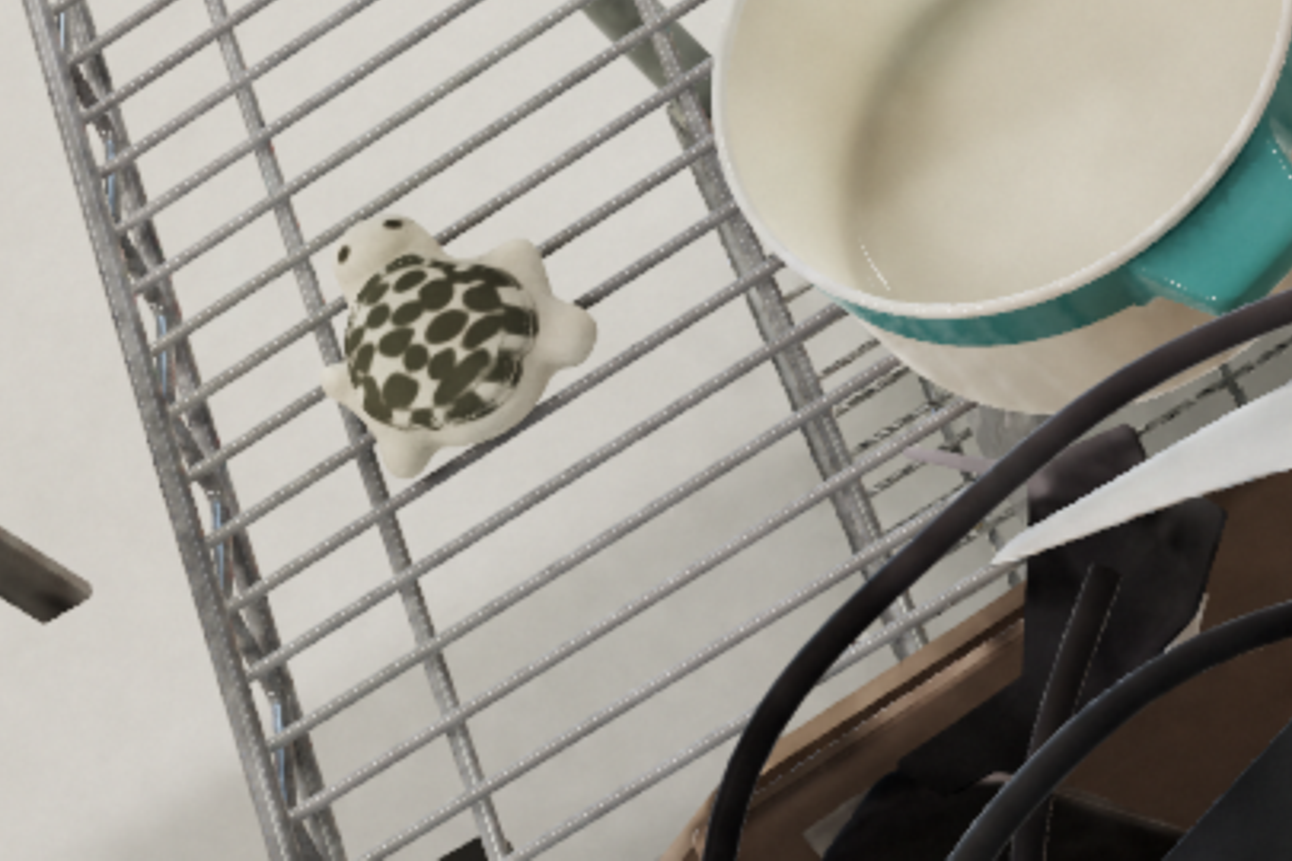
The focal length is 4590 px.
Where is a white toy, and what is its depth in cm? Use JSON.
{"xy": [467, 365], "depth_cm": 102.6}
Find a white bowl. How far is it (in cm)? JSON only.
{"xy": [942, 110], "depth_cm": 96.9}
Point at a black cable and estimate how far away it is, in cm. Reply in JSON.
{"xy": [1092, 626], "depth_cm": 66.3}
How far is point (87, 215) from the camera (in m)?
1.138
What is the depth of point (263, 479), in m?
2.037
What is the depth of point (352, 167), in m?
2.111
